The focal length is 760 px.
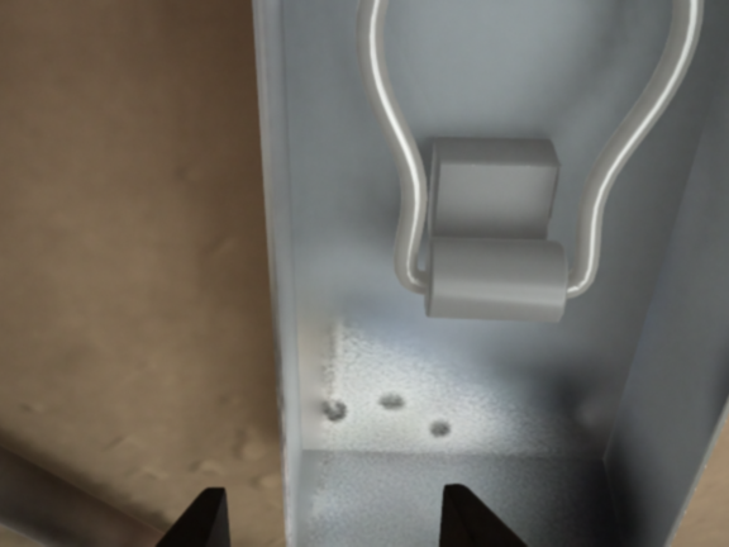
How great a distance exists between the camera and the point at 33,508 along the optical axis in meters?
0.222

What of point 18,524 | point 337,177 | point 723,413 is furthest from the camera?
point 18,524

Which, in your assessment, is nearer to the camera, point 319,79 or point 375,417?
point 319,79

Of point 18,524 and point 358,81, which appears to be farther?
point 18,524

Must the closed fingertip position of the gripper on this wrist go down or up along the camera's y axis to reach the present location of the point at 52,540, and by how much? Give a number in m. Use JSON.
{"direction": "down", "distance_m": 0.045}

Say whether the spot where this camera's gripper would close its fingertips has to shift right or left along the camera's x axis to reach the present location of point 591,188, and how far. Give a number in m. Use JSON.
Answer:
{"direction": "right", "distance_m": 0.052}

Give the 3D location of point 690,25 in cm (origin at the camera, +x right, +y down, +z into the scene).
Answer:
(6.0, -4.6, 14.5)

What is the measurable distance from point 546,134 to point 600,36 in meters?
0.025

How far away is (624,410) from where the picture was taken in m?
0.231

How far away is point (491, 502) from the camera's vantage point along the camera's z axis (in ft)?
0.774

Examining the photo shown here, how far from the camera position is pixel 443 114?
181 mm

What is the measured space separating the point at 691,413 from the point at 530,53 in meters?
0.090

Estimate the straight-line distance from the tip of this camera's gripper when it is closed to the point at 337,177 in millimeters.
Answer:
100

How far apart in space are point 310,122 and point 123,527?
0.147 m

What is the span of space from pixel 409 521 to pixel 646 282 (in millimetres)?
97

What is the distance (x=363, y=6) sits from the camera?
0.144 metres

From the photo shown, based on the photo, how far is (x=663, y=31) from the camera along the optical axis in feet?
0.553

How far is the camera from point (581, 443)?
0.246 m

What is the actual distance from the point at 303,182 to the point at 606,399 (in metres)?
0.115

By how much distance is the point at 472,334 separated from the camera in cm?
22.1

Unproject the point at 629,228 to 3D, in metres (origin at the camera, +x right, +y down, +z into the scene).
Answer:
(0.067, -0.011, 0.198)

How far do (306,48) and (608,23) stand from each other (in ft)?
0.215

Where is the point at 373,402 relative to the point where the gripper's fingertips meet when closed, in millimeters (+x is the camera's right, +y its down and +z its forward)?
(7, 4, 125)

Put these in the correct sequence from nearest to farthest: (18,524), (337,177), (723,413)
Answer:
(723,413)
(337,177)
(18,524)

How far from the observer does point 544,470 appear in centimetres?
24.6

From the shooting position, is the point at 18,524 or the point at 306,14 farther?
the point at 18,524

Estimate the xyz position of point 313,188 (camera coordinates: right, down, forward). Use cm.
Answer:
(-1.3, -2.2, 19.3)
